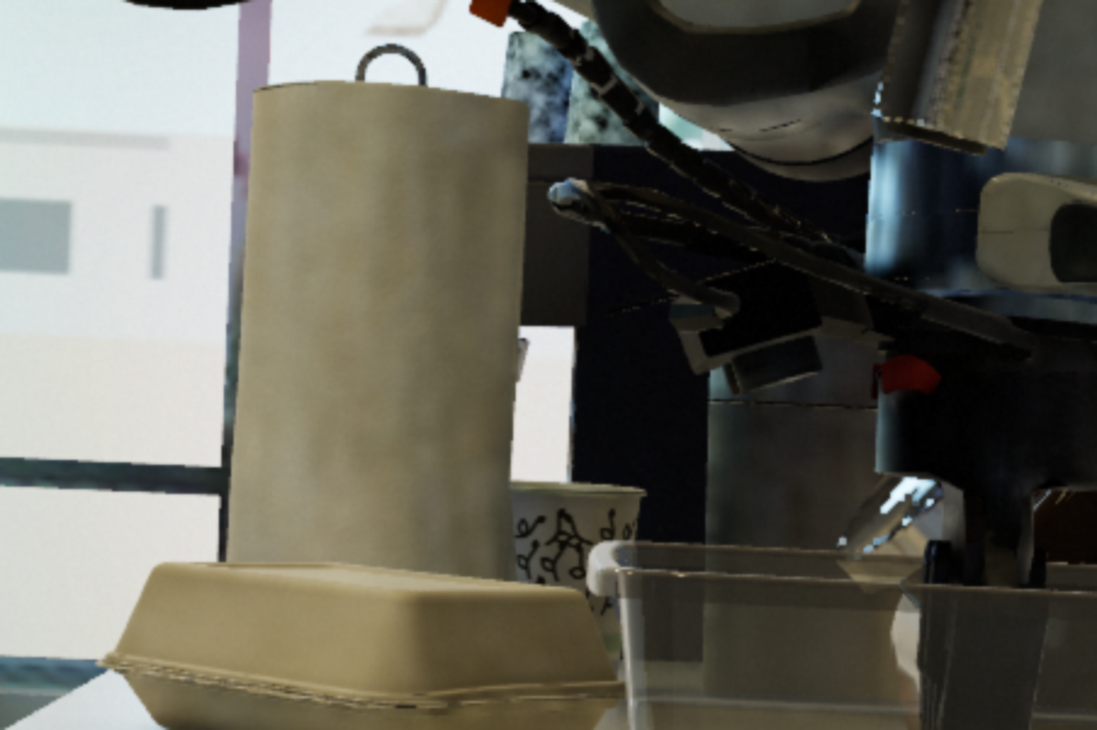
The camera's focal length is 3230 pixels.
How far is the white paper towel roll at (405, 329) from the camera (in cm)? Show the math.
Physical span ≈ 14.9 cm
Edge pixels: (241, 319), (520, 336)
Span in the image = sqrt((520 - 241)^2 + (336 - 319)^2) = 280 px
Depth = focal length * physical span / span in the image = 3230 * 14.9 / 280 = 171.9 cm
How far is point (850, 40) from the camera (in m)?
0.975
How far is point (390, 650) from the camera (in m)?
1.372
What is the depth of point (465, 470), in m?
1.699
